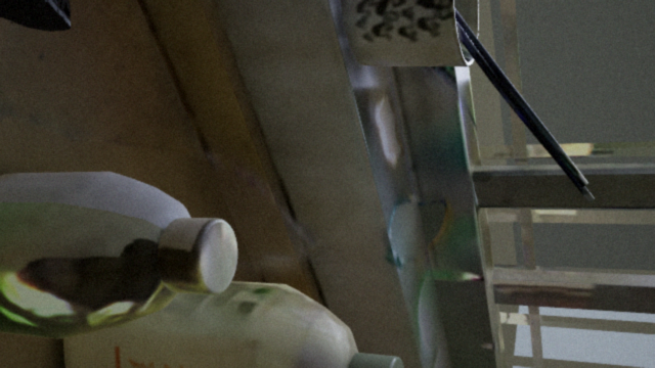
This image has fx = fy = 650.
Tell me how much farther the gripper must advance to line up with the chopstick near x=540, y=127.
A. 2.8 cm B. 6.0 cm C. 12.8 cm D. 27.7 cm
D. 27.7 cm
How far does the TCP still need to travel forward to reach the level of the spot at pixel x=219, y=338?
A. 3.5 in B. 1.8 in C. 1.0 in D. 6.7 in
D. 6.7 in
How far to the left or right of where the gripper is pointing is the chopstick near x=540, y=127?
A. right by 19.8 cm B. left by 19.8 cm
A. right by 19.8 cm
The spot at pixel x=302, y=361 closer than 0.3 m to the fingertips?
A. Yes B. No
A. Yes
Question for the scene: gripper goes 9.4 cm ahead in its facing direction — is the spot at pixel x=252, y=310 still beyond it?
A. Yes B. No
A. Yes
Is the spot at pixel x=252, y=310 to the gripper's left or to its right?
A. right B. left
A. right
